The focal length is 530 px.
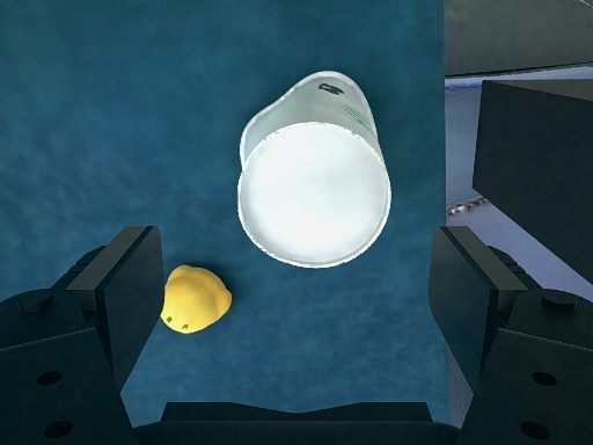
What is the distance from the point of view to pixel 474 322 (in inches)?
3.87

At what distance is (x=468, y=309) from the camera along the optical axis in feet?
0.333

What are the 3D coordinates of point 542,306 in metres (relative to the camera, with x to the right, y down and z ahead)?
(0.038, 0.013, 0.083)

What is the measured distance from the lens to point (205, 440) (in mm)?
56

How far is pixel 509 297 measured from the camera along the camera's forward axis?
0.298 feet

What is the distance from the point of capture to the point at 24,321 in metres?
0.078

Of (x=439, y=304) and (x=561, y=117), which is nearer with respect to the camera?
(x=439, y=304)

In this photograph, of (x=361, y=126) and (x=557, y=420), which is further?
(x=361, y=126)

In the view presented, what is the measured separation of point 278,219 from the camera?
188 millimetres

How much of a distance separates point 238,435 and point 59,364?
2.1 cm

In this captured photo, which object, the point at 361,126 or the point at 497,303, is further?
the point at 361,126

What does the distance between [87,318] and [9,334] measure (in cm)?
1.6

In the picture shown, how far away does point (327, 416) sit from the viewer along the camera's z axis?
0.201ft

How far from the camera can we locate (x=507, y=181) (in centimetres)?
59.5

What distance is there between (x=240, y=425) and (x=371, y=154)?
13.4cm

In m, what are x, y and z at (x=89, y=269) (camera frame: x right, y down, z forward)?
(-0.038, 0.009, 0.099)

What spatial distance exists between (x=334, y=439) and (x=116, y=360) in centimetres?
5.5

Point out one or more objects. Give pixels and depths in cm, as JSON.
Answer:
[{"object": "small yellow duck", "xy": [191, 311], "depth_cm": 25.3}, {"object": "white paper cup", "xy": [326, 131], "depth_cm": 17.9}]
